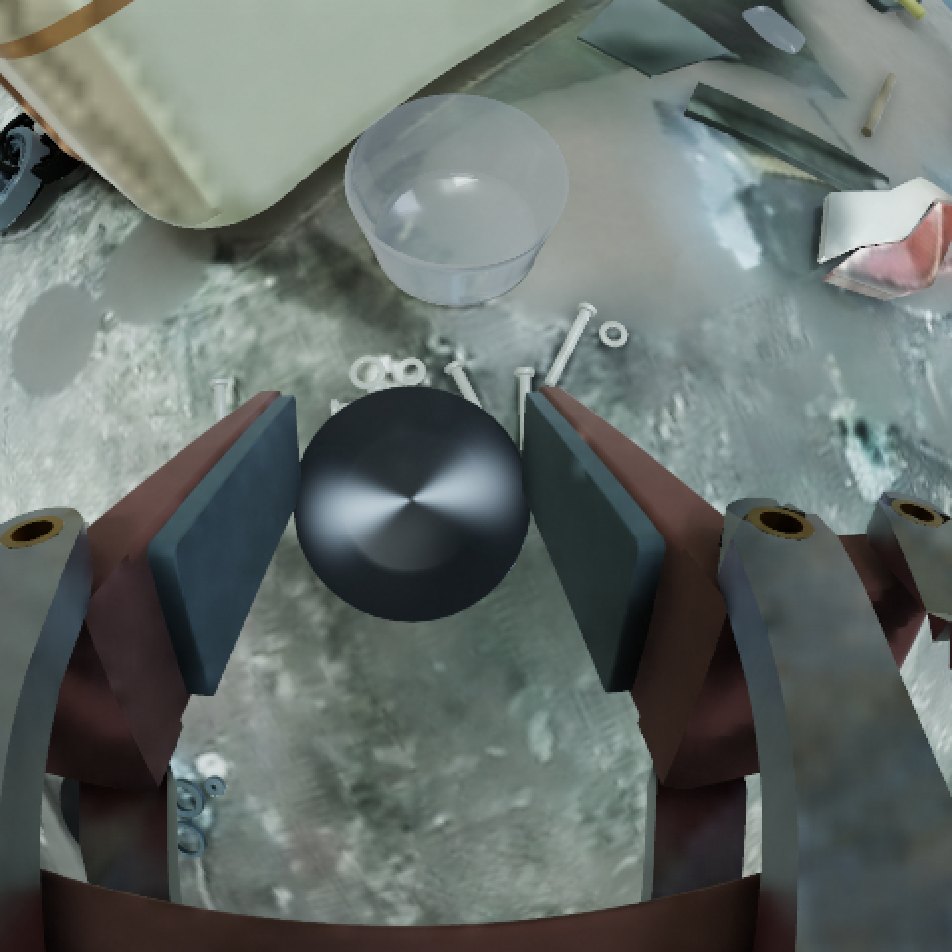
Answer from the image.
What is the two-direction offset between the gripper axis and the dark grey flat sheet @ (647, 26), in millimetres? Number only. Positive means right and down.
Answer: +115, -164
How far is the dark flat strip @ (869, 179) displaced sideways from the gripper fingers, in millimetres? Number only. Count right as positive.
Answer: +219
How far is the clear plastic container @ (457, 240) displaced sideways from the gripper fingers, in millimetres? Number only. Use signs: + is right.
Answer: +16
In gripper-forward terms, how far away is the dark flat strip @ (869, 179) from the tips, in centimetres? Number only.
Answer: 11.9
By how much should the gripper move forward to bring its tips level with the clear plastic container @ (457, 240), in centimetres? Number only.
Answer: 10.5
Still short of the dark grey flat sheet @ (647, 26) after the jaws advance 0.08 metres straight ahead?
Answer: yes
